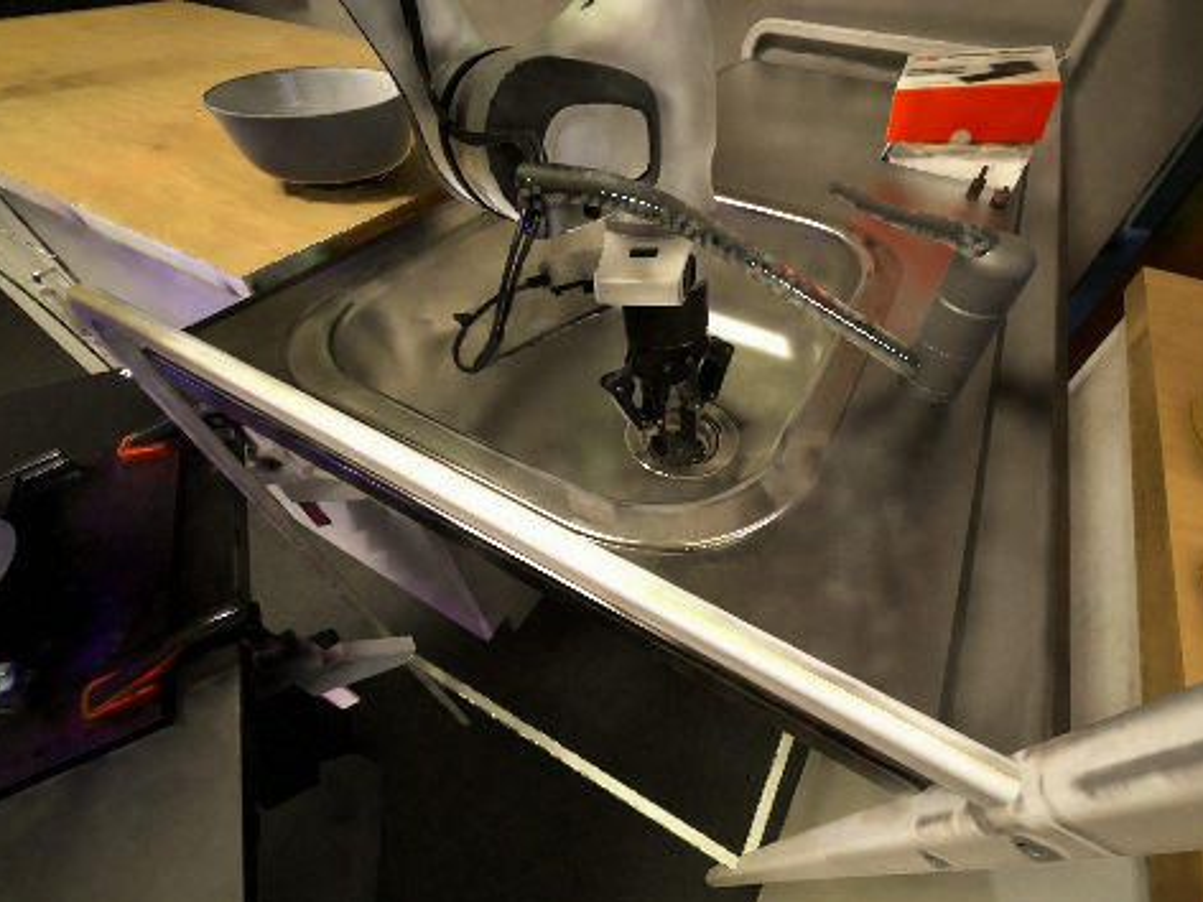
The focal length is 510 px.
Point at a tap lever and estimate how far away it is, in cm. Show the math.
Pixel: (977, 243)
Edges: (843, 201), (993, 247)
Span in pixels = √((993 - 843)² + (247 - 201)²) = 157 px
Real span ≈ 8.5 cm
Depth = focal length × real span / span in pixels = 510 × 8.5 / 157 = 27.6 cm
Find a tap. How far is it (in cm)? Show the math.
Pixel: (977, 319)
Edges: (932, 296), (995, 333)
Span in pixels = √((995 - 932)² + (333 - 296)²) = 73 px
Real span ≈ 4.3 cm
Depth = focal length × real span / span in pixels = 510 × 4.3 / 73 = 30.0 cm
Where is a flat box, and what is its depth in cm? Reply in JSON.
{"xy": [1000, 171], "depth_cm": 59.1}
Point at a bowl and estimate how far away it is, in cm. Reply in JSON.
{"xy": [279, 121], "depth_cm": 43.3}
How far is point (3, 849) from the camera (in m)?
0.295
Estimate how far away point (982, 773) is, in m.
0.145
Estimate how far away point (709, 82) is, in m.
0.325
